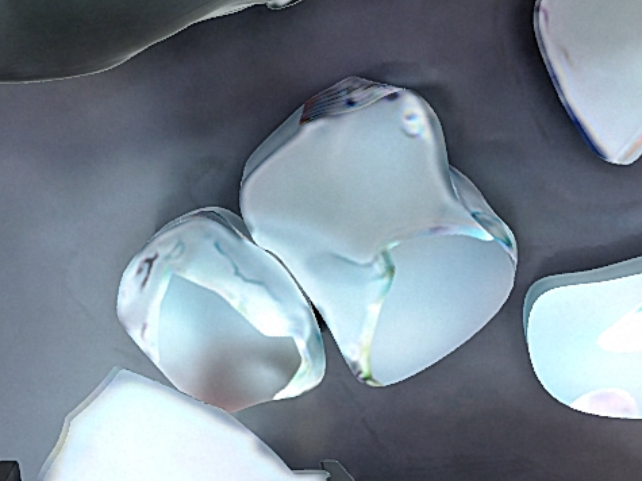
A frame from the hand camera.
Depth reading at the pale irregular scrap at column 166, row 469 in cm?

The pale irregular scrap at column 166, row 469 sits about 10.3 cm away.

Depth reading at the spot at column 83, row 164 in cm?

The spot at column 83, row 164 sits about 15.9 cm away.

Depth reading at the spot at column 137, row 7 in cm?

The spot at column 137, row 7 sits about 9.5 cm away.

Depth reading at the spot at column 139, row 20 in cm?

The spot at column 139, row 20 sits about 9.9 cm away.

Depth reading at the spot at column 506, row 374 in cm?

The spot at column 506, row 374 sits about 19.7 cm away.

